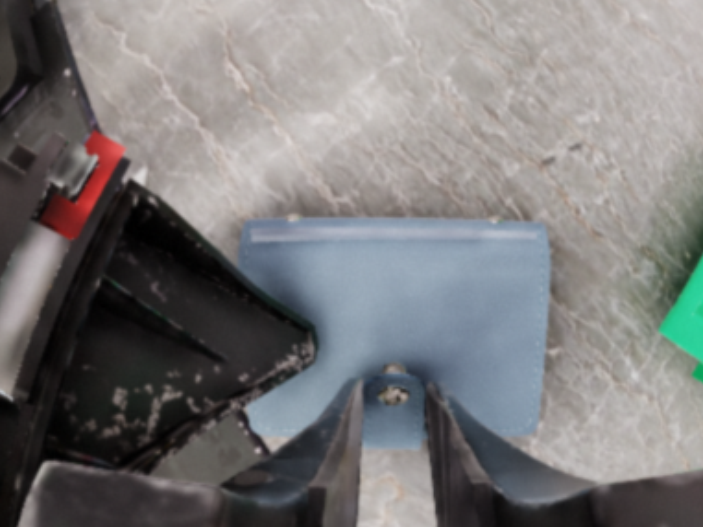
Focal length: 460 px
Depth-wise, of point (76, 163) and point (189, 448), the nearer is point (76, 163).
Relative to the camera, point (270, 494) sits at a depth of 6.1 centimetres.
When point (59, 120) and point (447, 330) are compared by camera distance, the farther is point (59, 120).
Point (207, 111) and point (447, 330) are 12.4 centimetres apart.
